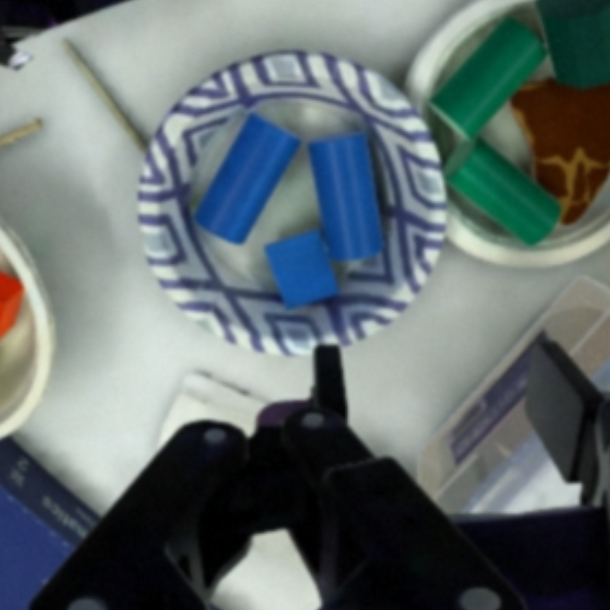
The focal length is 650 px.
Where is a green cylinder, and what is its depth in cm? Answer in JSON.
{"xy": [512, 55], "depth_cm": 28.6}
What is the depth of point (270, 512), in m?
0.12
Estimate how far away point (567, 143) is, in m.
0.32
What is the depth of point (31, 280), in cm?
29.2
